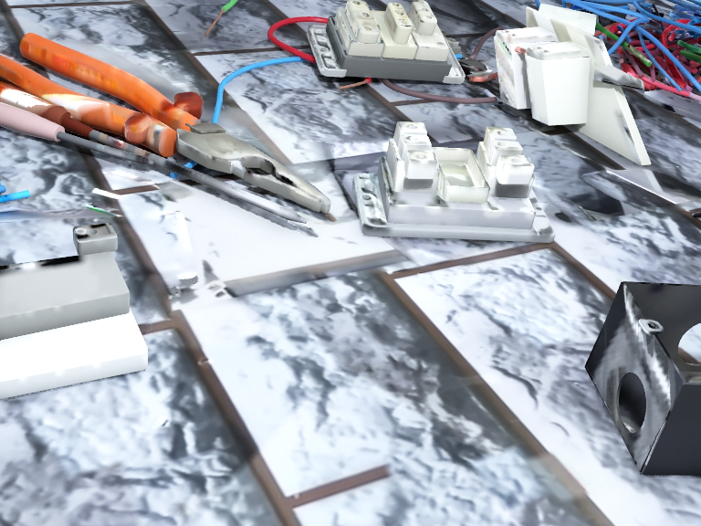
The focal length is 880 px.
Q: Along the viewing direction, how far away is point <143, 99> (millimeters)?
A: 468
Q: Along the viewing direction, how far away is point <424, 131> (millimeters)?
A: 424
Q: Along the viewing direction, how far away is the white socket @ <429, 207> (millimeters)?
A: 405
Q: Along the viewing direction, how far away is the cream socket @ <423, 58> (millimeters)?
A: 552
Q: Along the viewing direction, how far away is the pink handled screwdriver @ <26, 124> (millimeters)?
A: 436
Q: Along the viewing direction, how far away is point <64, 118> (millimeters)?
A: 444
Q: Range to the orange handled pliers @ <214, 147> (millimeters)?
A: 433
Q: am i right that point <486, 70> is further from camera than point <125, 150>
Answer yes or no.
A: yes
